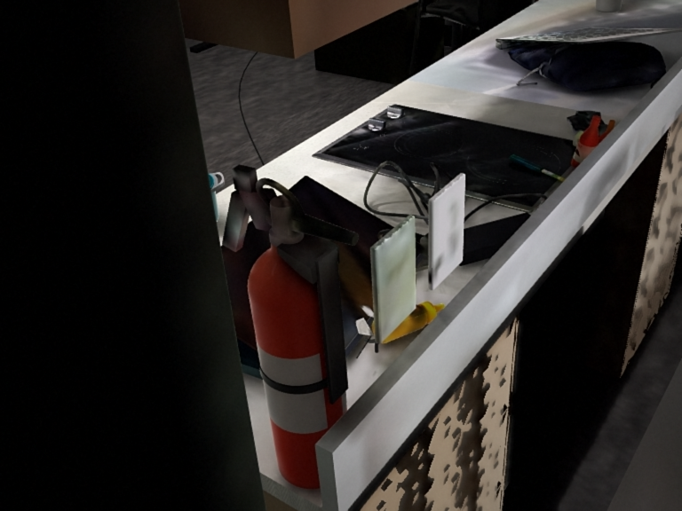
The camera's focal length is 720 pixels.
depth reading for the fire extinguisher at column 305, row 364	69.1 centimetres
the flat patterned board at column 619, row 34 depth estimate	177.1 centimetres
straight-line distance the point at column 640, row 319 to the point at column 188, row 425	172.6 centimetres
